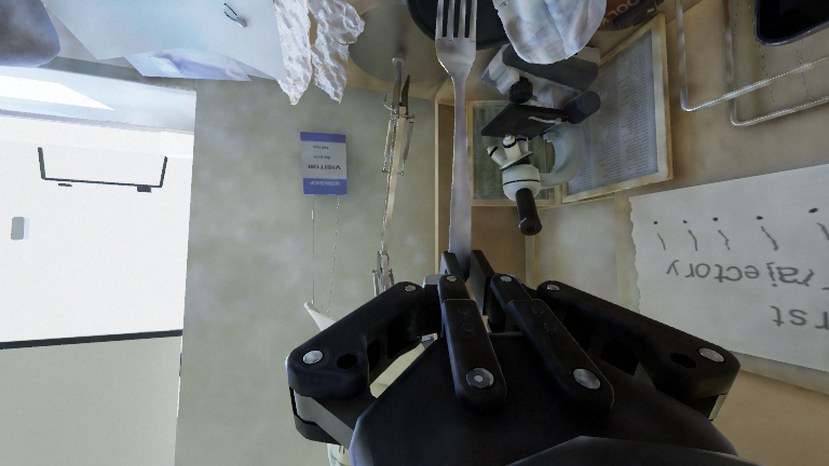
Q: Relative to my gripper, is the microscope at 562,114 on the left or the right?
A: Right, judging by the image.
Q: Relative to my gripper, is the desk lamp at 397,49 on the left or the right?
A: Left, judging by the image.
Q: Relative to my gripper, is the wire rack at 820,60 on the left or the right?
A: Right, judging by the image.
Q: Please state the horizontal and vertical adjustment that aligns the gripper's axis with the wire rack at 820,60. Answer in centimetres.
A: The alignment correction needed for the wire rack at 820,60 in the tool frame is 26.6 centimetres to the right and 12.6 centimetres up.
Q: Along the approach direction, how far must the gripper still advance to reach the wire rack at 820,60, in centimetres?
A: 7.2 centimetres.
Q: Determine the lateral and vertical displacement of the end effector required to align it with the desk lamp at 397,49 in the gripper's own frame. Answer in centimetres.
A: Go 4.9 centimetres to the left and 20.5 centimetres up.
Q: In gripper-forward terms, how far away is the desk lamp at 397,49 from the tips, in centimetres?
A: About 34.4 centimetres along the axis.
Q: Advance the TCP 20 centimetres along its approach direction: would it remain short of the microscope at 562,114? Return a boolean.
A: True
